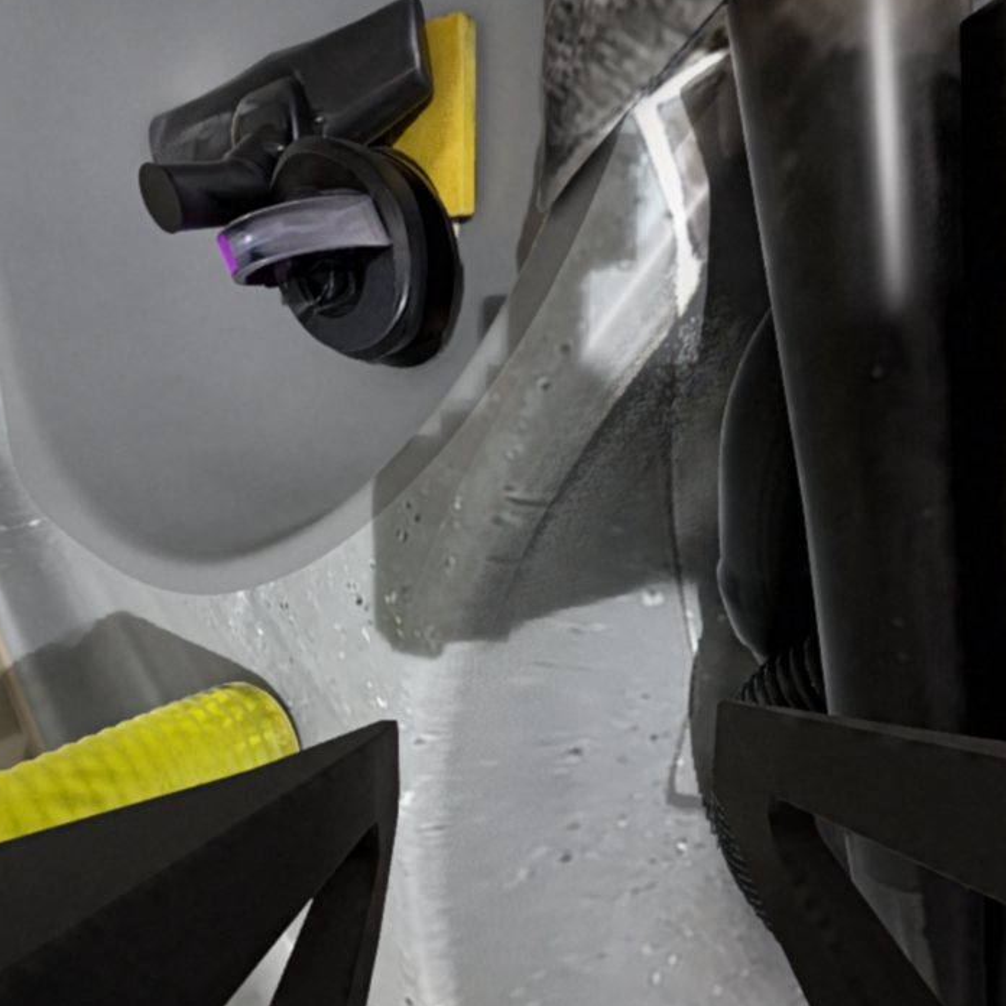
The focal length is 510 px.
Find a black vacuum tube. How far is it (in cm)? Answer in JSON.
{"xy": [844, 239], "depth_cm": 9.1}
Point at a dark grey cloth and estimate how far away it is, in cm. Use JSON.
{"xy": [622, 12], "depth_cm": 11.7}
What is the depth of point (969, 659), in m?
0.116
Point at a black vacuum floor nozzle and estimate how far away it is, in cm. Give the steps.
Pixel: (343, 77)
Endpoints: (143, 199), (427, 42)
Apparent size = √((427 − 143)² + (199 − 42)²) = 325 px
True size ≈ 20.8 cm
Depth = focal length × true size / apparent size = 510 × 20.8 / 325 = 32.6 cm
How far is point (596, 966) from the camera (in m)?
0.235
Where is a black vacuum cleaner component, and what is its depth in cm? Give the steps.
Pixel: (328, 231)
Endpoints: (270, 183), (455, 313)
Apparent size = √((455 − 270)² + (313 − 183)²) = 226 px
True size ≈ 14.6 cm
Depth = focal length × true size / apparent size = 510 × 14.6 / 226 = 32.9 cm
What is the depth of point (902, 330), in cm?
9.3
